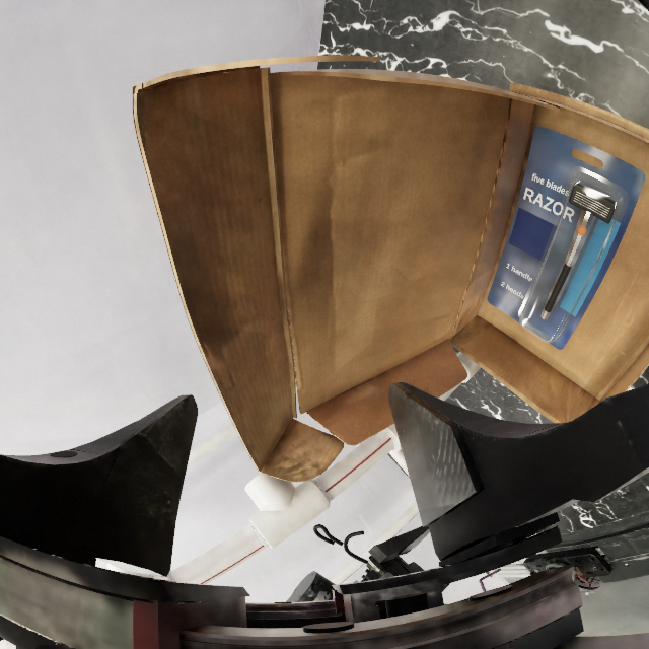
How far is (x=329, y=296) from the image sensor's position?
0.211 metres

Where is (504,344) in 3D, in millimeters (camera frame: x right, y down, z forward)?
(201, 22, 338)

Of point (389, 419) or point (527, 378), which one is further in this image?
point (527, 378)

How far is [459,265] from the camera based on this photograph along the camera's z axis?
10.60 inches

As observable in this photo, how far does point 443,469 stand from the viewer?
0.091 meters

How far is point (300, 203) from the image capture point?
0.523ft

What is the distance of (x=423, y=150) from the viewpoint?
17.6cm

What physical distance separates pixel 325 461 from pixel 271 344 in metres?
0.120

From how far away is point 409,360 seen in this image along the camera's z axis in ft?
1.069

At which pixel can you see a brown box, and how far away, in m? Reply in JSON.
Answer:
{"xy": [267, 176], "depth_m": 0.139}

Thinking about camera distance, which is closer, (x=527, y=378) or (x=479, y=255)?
(x=479, y=255)

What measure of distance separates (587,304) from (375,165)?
0.798 ft

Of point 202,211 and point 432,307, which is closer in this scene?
point 202,211

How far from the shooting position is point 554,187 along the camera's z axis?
227mm

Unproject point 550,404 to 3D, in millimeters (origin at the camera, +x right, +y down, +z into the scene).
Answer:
(227, 80, 279)

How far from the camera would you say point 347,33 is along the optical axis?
298 millimetres

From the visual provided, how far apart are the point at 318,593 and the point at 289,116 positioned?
461 millimetres

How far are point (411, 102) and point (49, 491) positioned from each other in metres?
0.214
